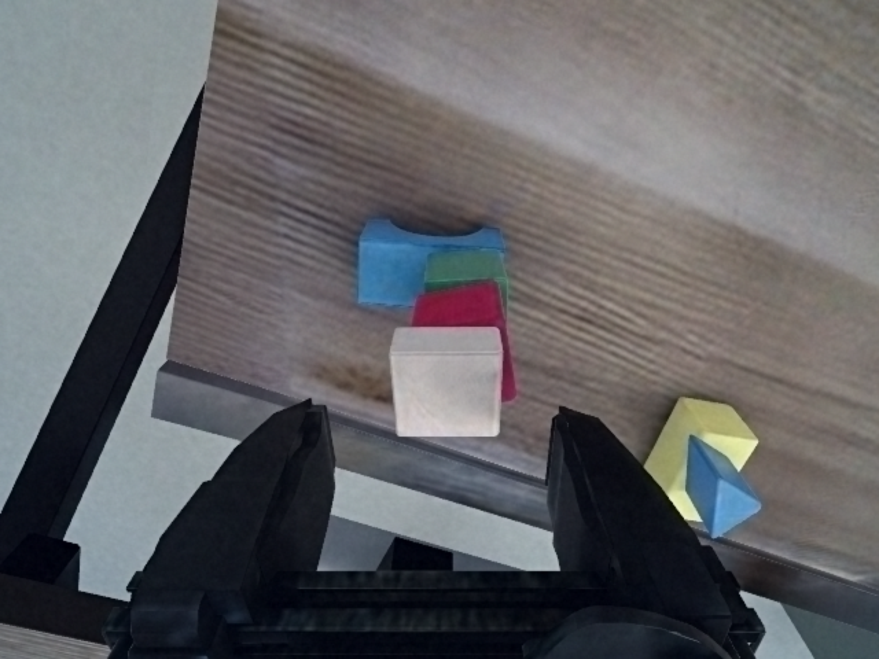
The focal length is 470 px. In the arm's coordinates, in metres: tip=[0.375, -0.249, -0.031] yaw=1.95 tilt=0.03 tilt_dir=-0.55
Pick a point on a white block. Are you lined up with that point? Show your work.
White block: at (426, 391)
Where the gripper would land: (441, 395)
Offset right in the image ≈ -0.005 m
Offset up in the image ≈ 0.002 m
Image right, in the arm's axes = (cos(yaw), sin(yaw)) = (cos(1.95), sin(1.95)) = (-0.370, 0.929)
Image up, in the arm's axes = (-sin(yaw), cos(yaw)) = (-0.929, -0.370)
Move = offset right · image right + offset up · image up = -0.005 · (-0.370, 0.929) + 0.002 · (-0.929, -0.370) = (0.000, -0.005) m
Goal = tip + move = (0.375, -0.249) + (0.000, -0.005) = (0.375, -0.254) m
Distance to move = √(0.000² + (-0.005)²) = 0.005 m
Lined up (within 0.02 m)? 0.005 < 0.02, so yes
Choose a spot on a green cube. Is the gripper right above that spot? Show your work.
Green cube: at (455, 262)
Where the gripper would land: (441, 395)
Offset right in the image ≈ 0.004 m
Offset up in the image ≈ 0.017 m
Image right, in the arm's axes = (cos(yaw), sin(yaw)) = (cos(1.95), sin(1.95)) = (-0.370, 0.929)
Image up, in the arm's axes = (-sin(yaw), cos(yaw)) = (-0.929, -0.370)
Move = offset right · image right + offset up · image up = 0.004 · (-0.370, 0.929) + 0.017 · (-0.929, -0.370) = (-0.017, -0.003) m
Goal = tip + move = (0.375, -0.249) + (-0.017, -0.003) = (0.358, -0.252) m
Distance to move = √((-0.017)² + (-0.003)²) = 0.017 m
Lined up (within 0.02 m)? 0.017 < 0.02, so yes
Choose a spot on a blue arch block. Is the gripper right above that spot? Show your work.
Blue arch block: at (381, 269)
Where the gripper would land: (441, 395)
Offset right in the image ≈ -0.027 m
Offset up in the image ≈ 0.009 m
Image right, in the arm's axes = (cos(yaw), sin(yaw)) = (cos(1.95), sin(1.95)) = (-0.370, 0.929)
Image up, in the arm's axes = (-sin(yaw), cos(yaw)) = (-0.929, -0.370)
Move = offset right · image right + offset up · image up = -0.027 · (-0.370, 0.929) + 0.009 · (-0.929, -0.370) = (0.002, -0.028) m
Goal = tip + move = (0.375, -0.249) + (0.002, -0.028) = (0.377, -0.277) m
Distance to move = √(0.002² + (-0.028)²) = 0.028 m
Lined up (within 0.02 m)? 0.028 ≥ 0.02, so no
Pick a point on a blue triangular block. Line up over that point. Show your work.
Blue triangular block: at (717, 490)
Where the gripper would land: (441, 395)
Offset right in the image ≈ 0.120 m
Offset up in the image ≈ -0.081 m
Image right, in the arm's axes = (cos(yaw), sin(yaw)) = (cos(1.95), sin(1.95)) = (-0.370, 0.929)
Image up, in the arm's axes = (-sin(yaw), cos(yaw)) = (-0.929, -0.370)
Move = offset right · image right + offset up · image up = 0.120 · (-0.370, 0.929) + (-0.081) · (-0.929, -0.370) = (0.031, 0.141) m
Goal = tip + move = (0.375, -0.249) + (0.031, 0.141) = (0.406, -0.108) m
Distance to move = √(0.031² + 0.141²) = 0.144 m
Lined up already (within 0.02 m)? 0.144 ≥ 0.02, so no
